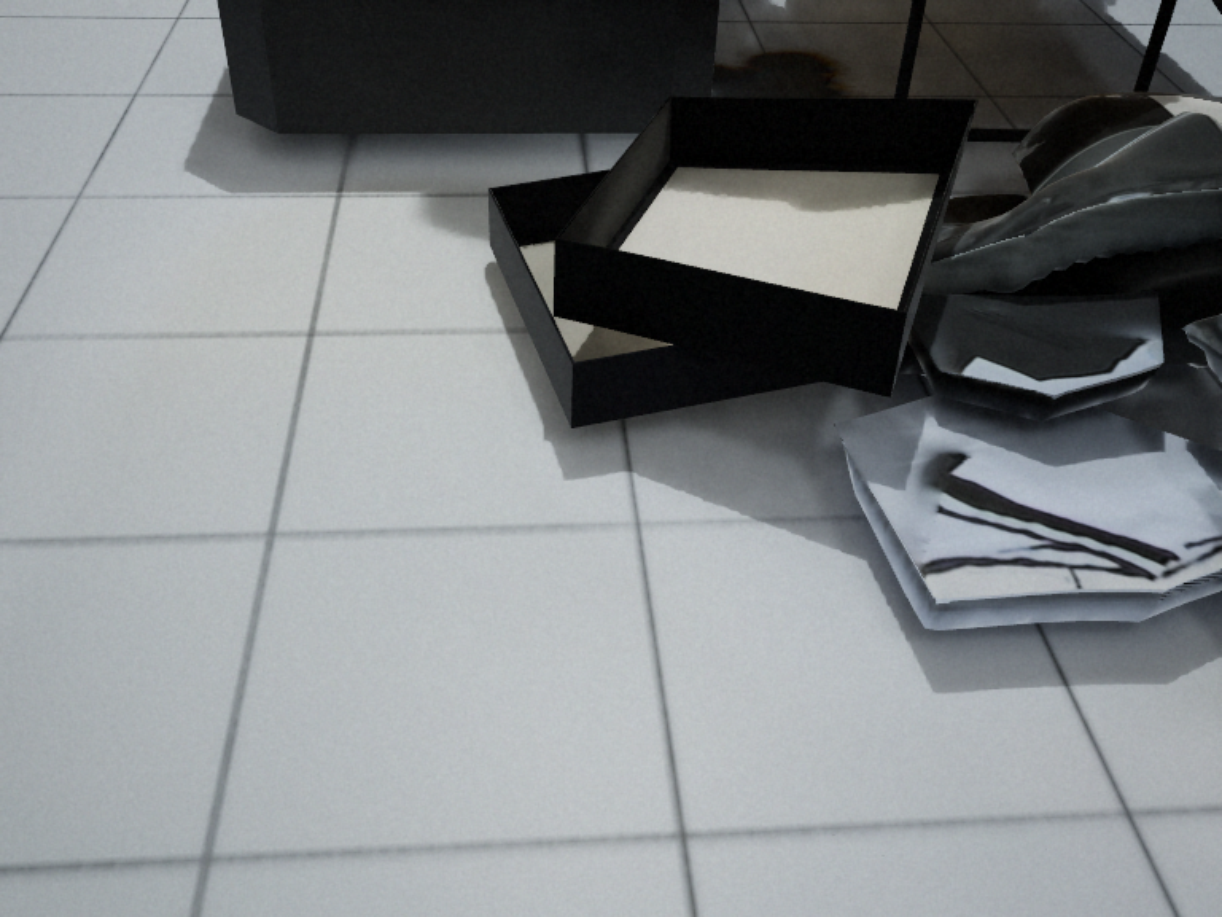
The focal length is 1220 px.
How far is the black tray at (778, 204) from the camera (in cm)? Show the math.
True span ≈ 32.3 cm
Opposite edges: (610, 170), (933, 248)
Apparent span = √((933 - 610)² + (248 - 170)²) = 332 px
Depth = focal length × true span / apparent span = 1220 × 32.3 / 332 = 118.7 cm
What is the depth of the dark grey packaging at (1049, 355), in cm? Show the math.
True span ≈ 20.4 cm
Opposite edges: (918, 358), (1162, 354)
Apparent span = √((1162 - 918)² + (358 - 354)²) = 244 px
Depth = focal length × true span / apparent span = 1220 × 20.4 / 244 = 102.0 cm
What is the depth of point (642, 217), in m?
1.261
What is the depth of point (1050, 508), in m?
0.972
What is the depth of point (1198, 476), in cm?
102.7
